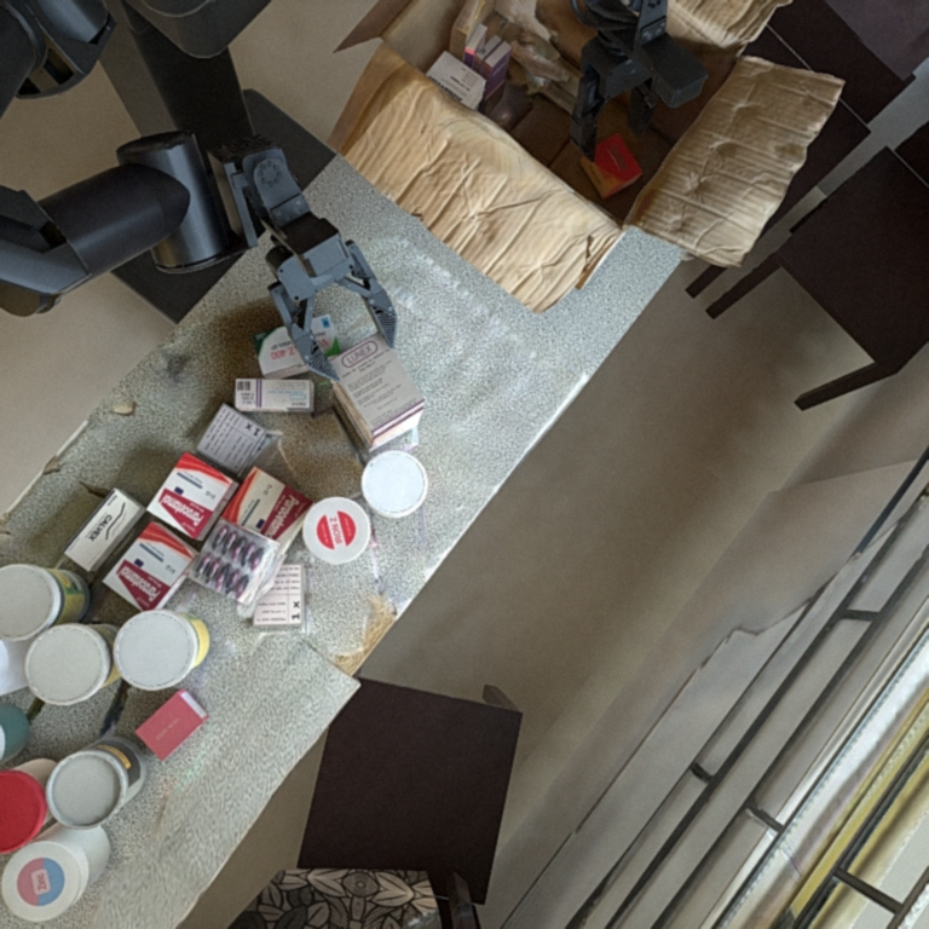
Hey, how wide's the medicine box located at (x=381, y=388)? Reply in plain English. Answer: The real width of the medicine box located at (x=381, y=388) is roughly 7.4 centimetres.
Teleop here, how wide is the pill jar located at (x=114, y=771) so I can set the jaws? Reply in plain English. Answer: The true width of the pill jar located at (x=114, y=771) is 8.4 centimetres.
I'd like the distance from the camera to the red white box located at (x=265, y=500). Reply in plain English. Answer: From the lens, the red white box located at (x=265, y=500) is about 108.6 centimetres away.
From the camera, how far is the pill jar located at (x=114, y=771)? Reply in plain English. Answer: The camera's distance to the pill jar located at (x=114, y=771) comes out to 97.6 centimetres.
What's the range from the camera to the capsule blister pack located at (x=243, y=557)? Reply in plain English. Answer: The depth at the capsule blister pack located at (x=243, y=557) is 106.1 centimetres.
